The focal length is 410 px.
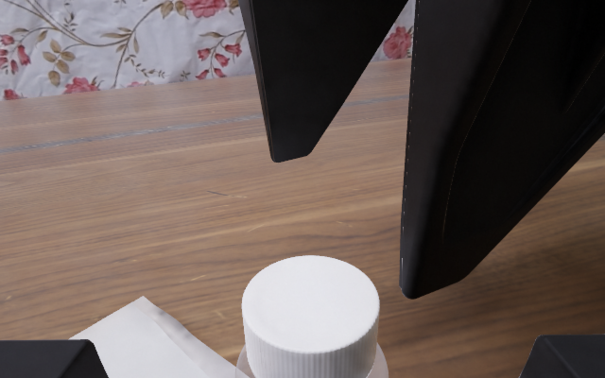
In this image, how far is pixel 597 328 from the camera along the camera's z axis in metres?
0.198

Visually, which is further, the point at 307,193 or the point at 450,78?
the point at 307,193

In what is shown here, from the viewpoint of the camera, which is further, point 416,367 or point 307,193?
point 307,193

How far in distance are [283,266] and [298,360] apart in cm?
3.1

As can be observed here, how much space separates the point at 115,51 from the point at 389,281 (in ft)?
2.160

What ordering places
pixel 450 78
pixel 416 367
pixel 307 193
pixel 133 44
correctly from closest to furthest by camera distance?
1. pixel 450 78
2. pixel 416 367
3. pixel 307 193
4. pixel 133 44

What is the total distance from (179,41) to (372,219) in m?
0.567

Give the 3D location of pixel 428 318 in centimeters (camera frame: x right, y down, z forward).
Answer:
(6.4, 6.6, 20.9)

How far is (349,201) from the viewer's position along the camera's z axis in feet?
1.049

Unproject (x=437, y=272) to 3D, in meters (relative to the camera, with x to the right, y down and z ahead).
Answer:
(0.022, 0.013, 0.066)

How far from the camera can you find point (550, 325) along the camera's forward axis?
0.201 m

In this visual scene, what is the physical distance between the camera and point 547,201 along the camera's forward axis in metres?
0.305

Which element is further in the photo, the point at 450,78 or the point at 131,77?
the point at 131,77

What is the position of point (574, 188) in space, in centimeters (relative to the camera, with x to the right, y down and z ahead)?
(21.1, 0.0, 32.0)

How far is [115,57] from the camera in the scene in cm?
70.4

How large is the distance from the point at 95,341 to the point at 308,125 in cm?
16.1

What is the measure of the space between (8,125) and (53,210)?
1.012 ft

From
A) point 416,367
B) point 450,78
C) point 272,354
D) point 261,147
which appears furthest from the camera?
point 261,147

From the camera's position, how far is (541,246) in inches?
10.14

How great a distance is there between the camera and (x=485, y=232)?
0.065m

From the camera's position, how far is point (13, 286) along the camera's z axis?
0.815 ft

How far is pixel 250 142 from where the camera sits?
447 millimetres

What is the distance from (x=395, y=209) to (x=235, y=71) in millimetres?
545
